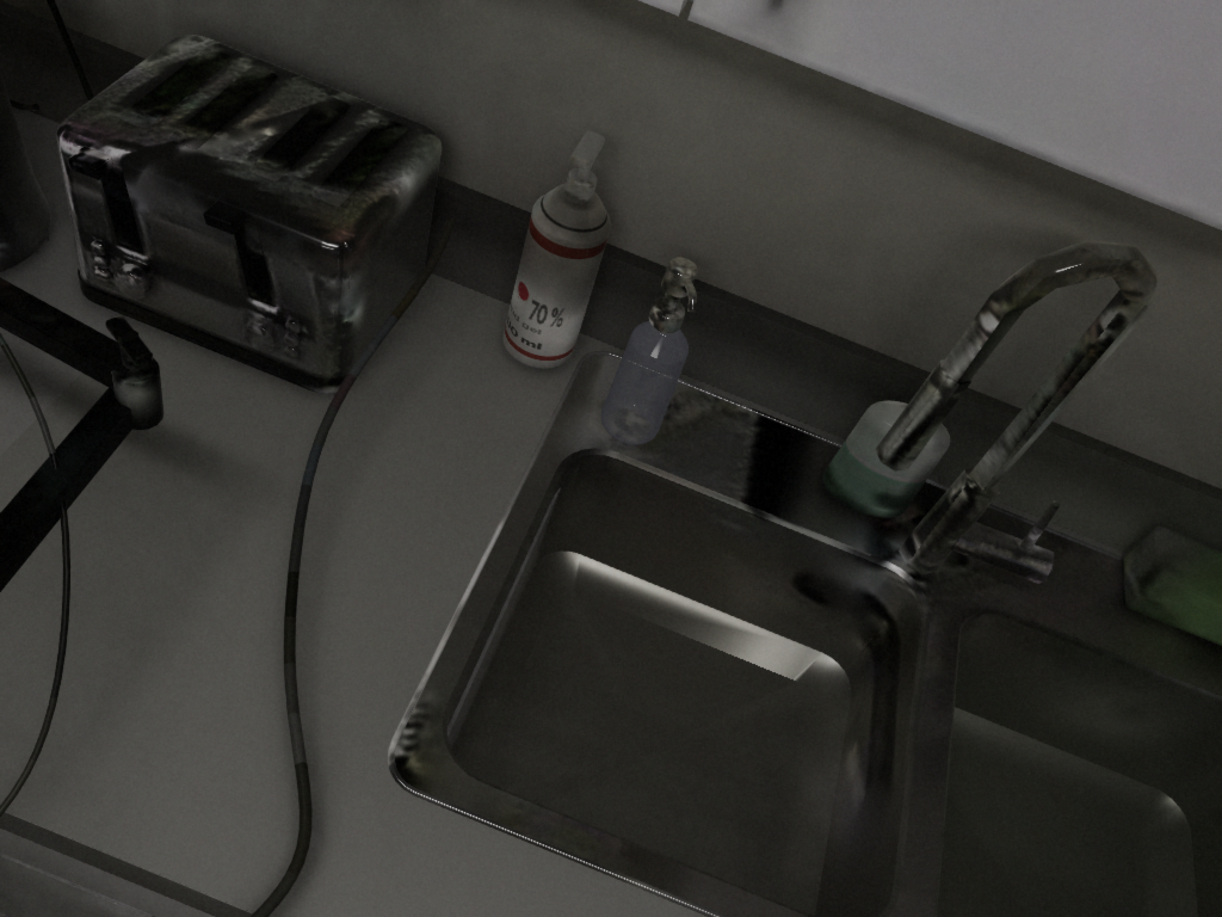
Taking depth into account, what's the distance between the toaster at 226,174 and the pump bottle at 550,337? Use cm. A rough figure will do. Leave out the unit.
32
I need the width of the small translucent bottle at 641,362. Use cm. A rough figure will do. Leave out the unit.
5
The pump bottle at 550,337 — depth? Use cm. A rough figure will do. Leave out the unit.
104
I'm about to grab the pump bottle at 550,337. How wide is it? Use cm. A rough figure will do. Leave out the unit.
7
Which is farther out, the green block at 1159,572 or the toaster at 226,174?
green block
